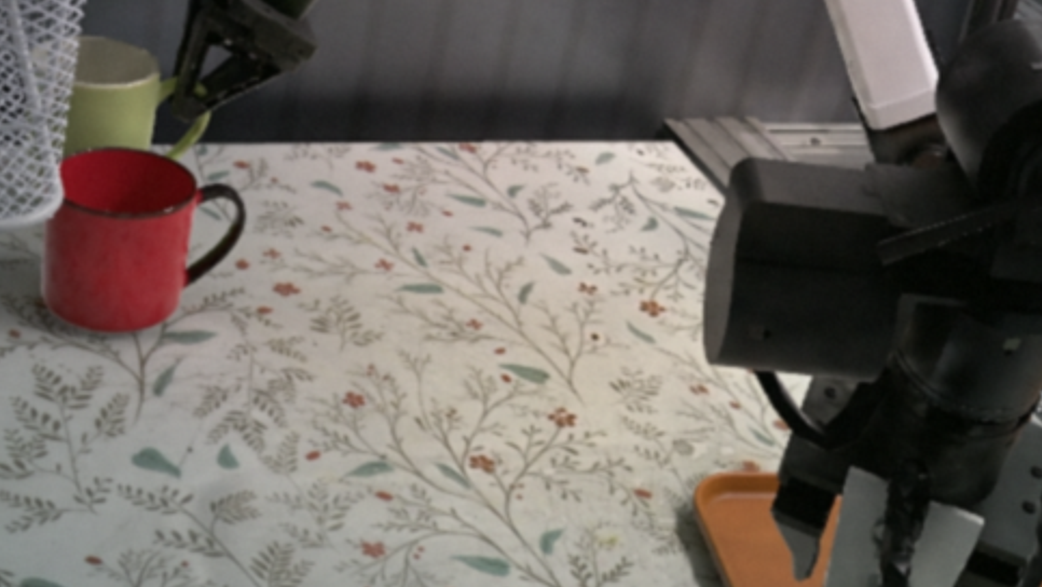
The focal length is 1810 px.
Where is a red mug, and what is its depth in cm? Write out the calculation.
Position in the image: (124, 264)
Edges: (122, 332), (158, 153)
Size in the image = sqrt((158 - 122)^2 + (332 - 153)^2) = 183 px
Actual size: about 11.5 cm
Distance = focal length * actual size / size in the image = 1810 * 11.5 / 183 = 113.7 cm
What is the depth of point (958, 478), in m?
0.67
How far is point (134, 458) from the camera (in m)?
0.99
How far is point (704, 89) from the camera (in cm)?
155.7
